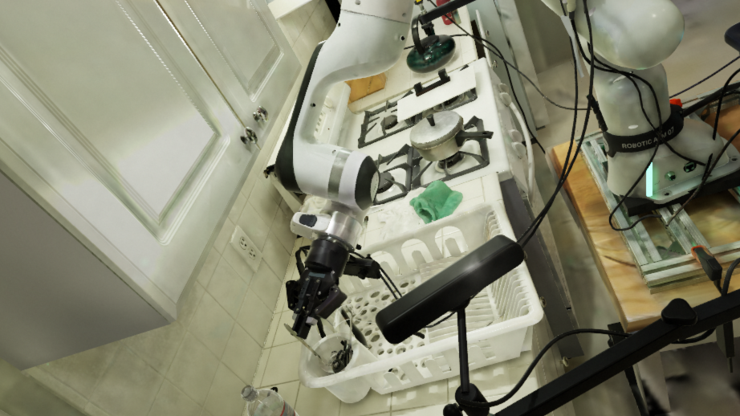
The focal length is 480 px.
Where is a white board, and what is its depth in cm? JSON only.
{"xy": [419, 99], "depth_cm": 173.2}
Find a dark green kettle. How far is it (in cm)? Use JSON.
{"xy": [439, 50], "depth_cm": 185.1}
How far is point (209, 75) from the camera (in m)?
0.76
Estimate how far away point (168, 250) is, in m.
0.57
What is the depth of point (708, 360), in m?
1.45
